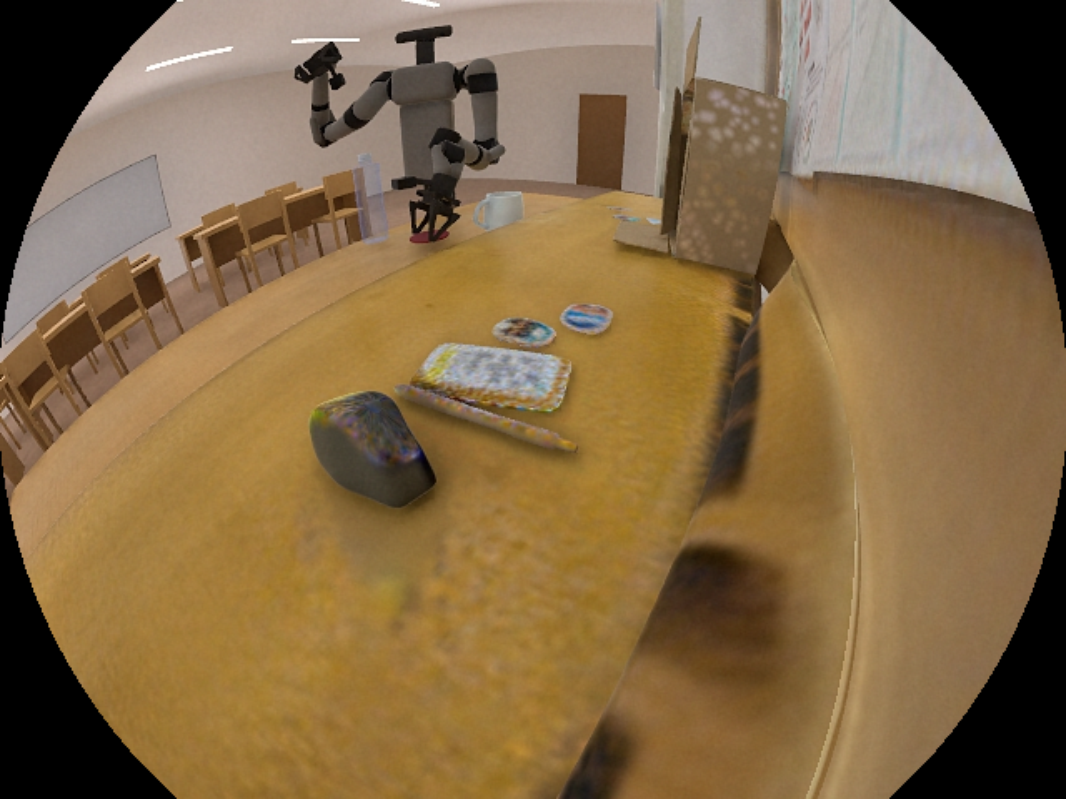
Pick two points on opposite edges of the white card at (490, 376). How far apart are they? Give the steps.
True size ≈ 12.3 cm
Edge pixels: (419, 366), (566, 387)
Apparent size = √((566 − 419)² + (387 − 366)²) = 148 px
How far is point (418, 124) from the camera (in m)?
0.889
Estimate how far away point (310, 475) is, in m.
0.212
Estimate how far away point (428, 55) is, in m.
0.750
